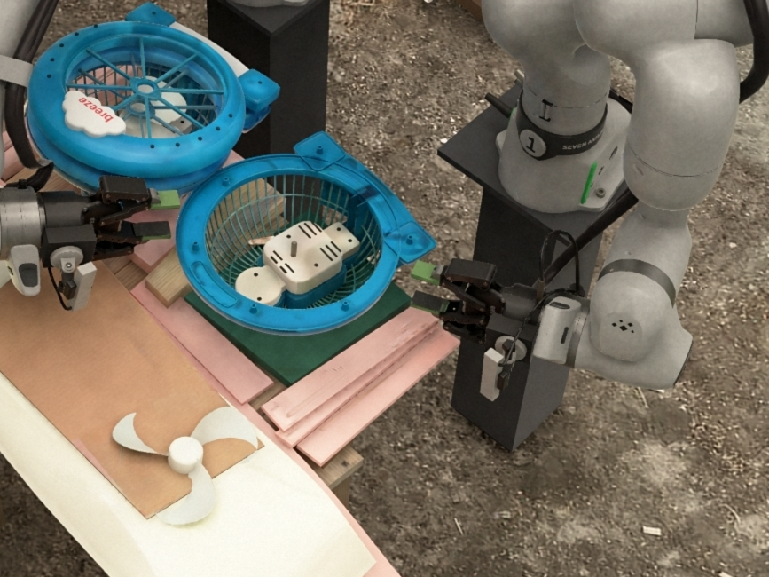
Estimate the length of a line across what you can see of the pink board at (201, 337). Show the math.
True span ≈ 4.8 cm
Endpoints: (188, 351), (213, 326)
Span in the image = √((213 - 188)² + (351 - 326)²) = 35 px
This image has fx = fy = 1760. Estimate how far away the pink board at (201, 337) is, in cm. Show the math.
Distance from the camera = focal length × true span / span in the image = 1760 × 4.8 / 35 = 241.4 cm
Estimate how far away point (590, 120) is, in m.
2.297
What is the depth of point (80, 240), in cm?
213.9
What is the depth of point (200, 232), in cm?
225.4
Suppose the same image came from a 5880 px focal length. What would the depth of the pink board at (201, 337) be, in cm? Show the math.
Distance from the camera = focal length × true span / span in the image = 5880 × 4.8 / 35 = 806.4 cm
